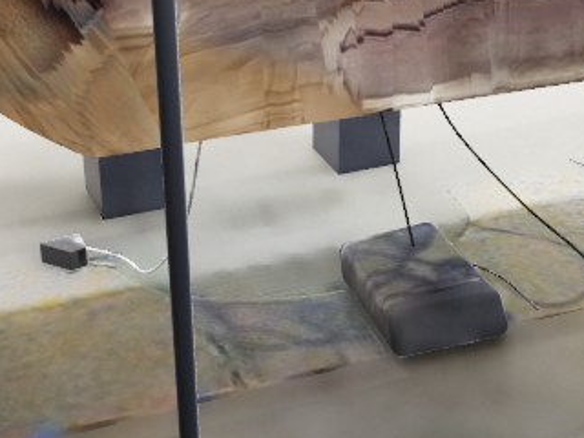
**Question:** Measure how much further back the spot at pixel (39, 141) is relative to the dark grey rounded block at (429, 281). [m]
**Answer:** 0.69

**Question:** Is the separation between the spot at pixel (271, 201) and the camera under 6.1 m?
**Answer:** yes

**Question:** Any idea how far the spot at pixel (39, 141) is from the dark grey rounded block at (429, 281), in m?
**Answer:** 1.08

